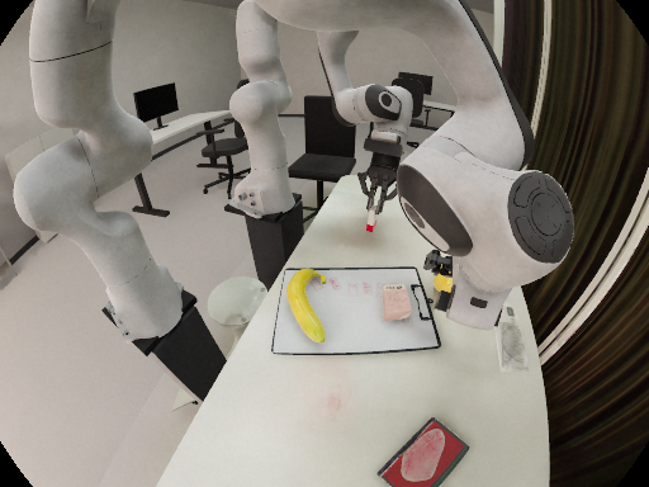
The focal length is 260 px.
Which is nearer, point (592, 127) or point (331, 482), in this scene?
point (331, 482)

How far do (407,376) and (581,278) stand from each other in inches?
20.35

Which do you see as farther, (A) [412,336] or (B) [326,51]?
(B) [326,51]

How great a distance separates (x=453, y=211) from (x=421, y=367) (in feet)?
1.050

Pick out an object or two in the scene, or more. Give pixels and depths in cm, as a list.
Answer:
- yellow banana [304, 277]: 53.5 cm
- pink tissue pack [392, 307]: 46.9 cm

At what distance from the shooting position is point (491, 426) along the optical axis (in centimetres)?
29.1

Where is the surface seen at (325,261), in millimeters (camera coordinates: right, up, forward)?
(2, -44, 622)

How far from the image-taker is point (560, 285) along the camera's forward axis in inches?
19.13

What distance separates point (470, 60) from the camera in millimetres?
165

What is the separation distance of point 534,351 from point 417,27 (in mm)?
588

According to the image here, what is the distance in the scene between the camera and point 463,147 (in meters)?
0.201

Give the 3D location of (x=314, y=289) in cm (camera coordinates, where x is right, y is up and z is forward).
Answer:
(-2.0, -9.7, 54.5)

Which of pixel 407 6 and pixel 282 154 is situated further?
pixel 282 154

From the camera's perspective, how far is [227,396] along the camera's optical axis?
0.356 m

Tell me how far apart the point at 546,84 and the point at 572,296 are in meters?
0.636

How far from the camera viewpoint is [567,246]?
137 mm

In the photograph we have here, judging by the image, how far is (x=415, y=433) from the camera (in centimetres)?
30.7

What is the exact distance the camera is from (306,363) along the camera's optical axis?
414 millimetres
